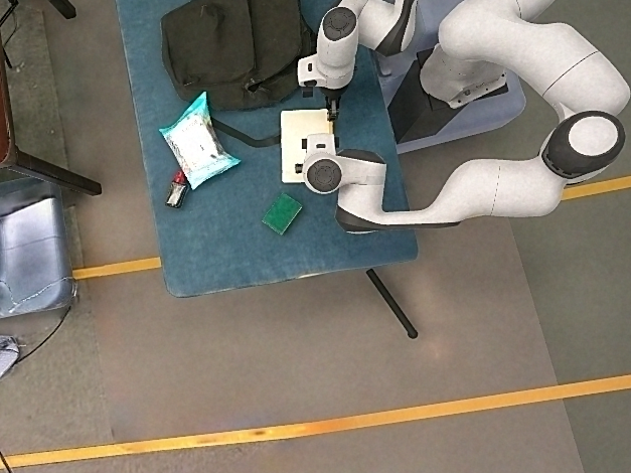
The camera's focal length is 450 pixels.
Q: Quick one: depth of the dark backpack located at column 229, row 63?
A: 4.2 ft
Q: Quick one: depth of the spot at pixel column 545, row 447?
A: 6.8 ft
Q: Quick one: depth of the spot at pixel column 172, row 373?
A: 6.6 ft
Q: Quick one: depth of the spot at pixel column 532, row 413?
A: 6.8 ft
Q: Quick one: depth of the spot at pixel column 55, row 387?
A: 6.5 ft
